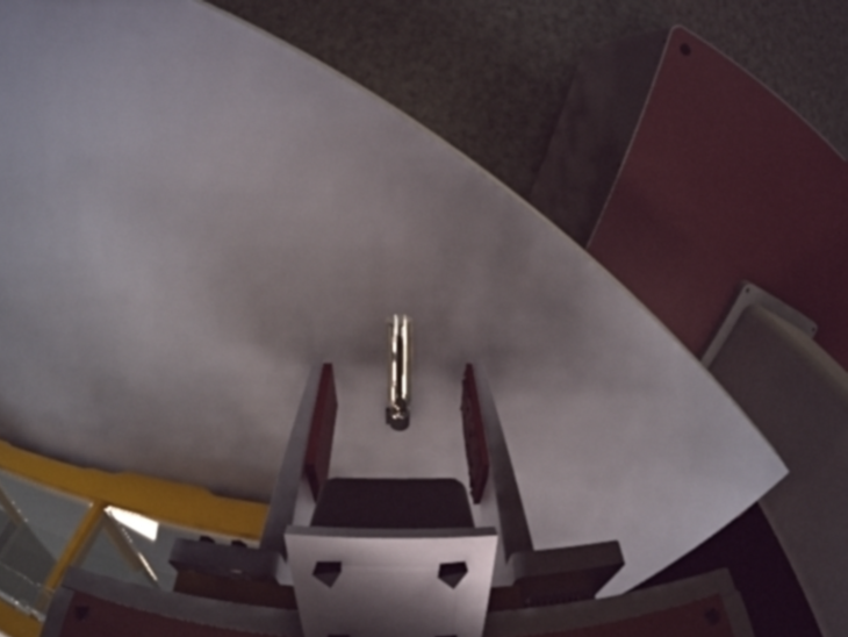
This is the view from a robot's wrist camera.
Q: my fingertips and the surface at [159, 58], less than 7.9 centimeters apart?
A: nope
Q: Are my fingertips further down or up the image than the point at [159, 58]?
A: The fingertips are further down in the image.
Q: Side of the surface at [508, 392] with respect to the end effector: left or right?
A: Pretty sure it's right.
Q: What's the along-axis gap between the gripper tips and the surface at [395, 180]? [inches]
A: 0.7 inches along the approach axis.
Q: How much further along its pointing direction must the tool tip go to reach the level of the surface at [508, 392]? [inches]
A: Roughly 0.3 inches.
